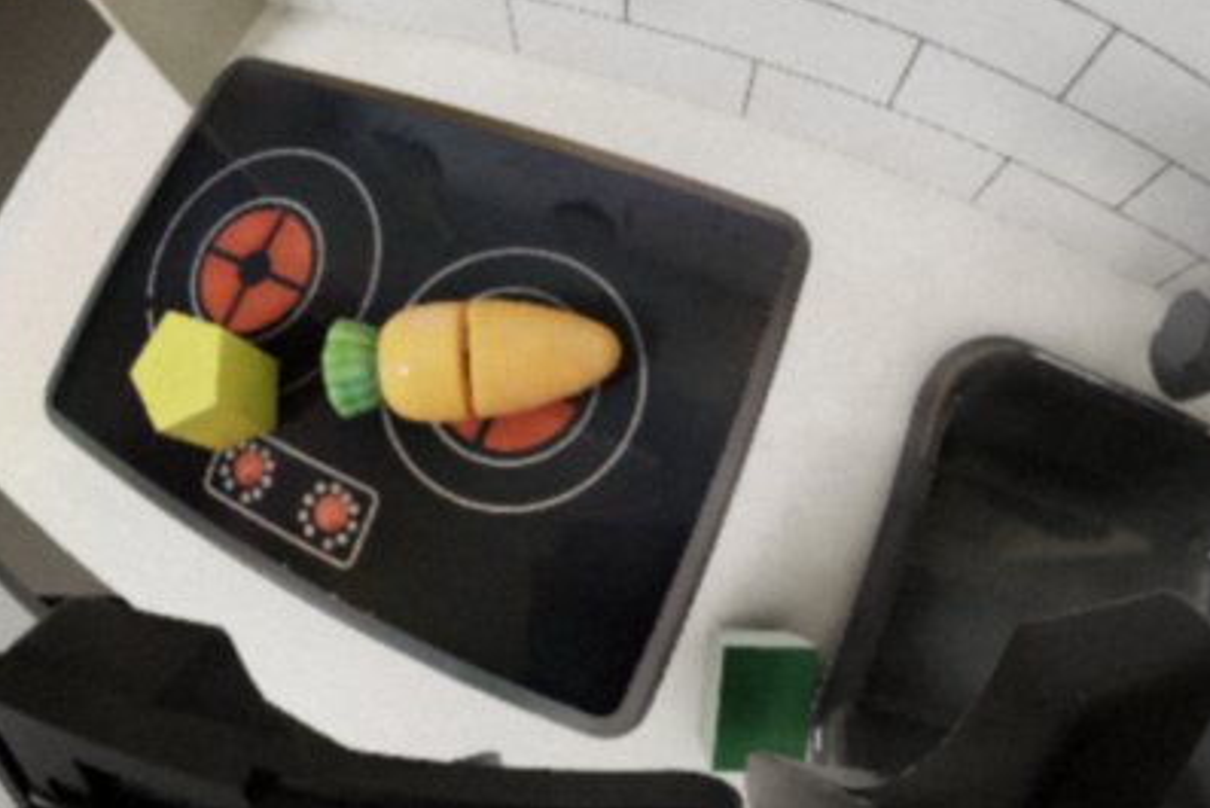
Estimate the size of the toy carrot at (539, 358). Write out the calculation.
Real size ≈ 4.6 cm
Endpoints: (467, 358), (618, 358)
Size in pixels = 618 − 467 = 151 px
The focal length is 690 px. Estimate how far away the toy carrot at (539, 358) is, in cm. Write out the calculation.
Depth = focal length × real size ÷ size in pixels = 690 × 4.6 ÷ 151 = 21.0 cm
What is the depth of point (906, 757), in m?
0.206
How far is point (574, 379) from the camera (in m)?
0.204
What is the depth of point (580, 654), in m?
0.198
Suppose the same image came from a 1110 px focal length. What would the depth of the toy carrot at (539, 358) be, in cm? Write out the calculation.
Depth = focal length × real size ÷ size in pixels = 1110 × 4.6 ÷ 151 = 33.8 cm
